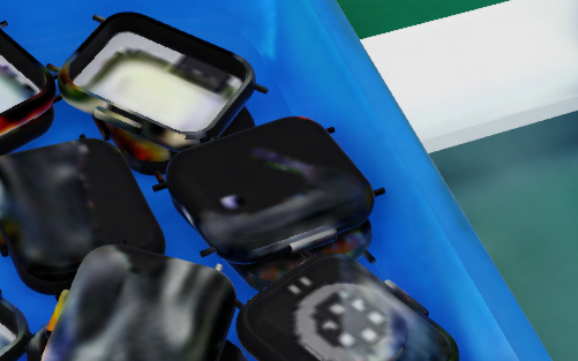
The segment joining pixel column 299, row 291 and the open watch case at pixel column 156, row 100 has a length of 77 millimeters.
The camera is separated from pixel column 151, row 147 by 465 millimeters.
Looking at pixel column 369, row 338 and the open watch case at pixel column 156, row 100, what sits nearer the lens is pixel column 369, row 338.
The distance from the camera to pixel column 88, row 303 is 412 millimeters.
